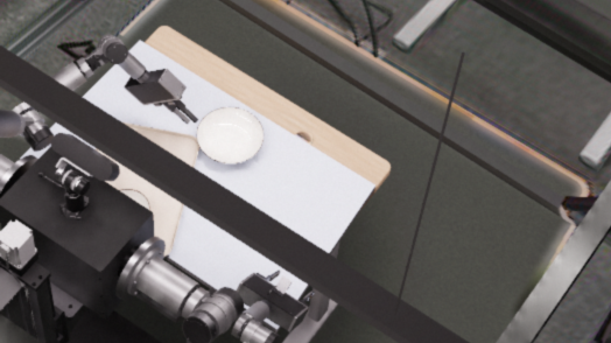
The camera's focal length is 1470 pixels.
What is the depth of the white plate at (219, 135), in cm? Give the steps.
Physical size ≈ 17.9 cm
Edges: (195, 135), (263, 135)
Size in the image = 263 - 195 = 68 px
Distance from the camera = focal length * physical size / size in the image = 1470 * 17.9 / 68 = 387.0 cm
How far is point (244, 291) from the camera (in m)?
3.453
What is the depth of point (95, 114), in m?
2.313
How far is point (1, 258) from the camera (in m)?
3.041
